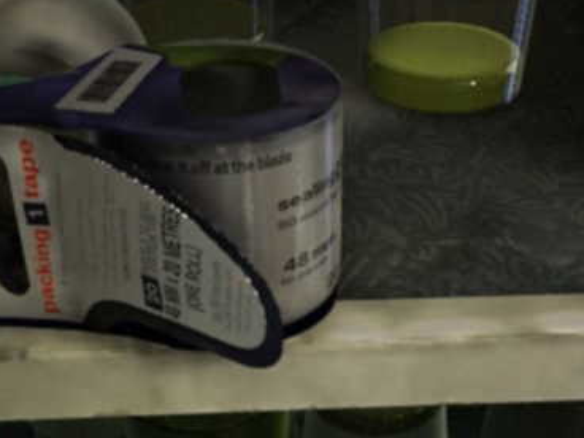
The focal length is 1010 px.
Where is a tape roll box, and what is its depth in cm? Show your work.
Pixel: (207, 191)
Opposite edges: (121, 46), (121, 336)
Size in pixels = 336 - 46 = 290 px
Real size ≈ 6.7 cm
Depth = focal length * real size / size in pixels = 1010 * 6.7 / 290 = 23.3 cm
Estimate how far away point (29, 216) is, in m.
0.23
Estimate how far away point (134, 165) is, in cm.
20.3
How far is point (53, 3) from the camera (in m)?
0.26
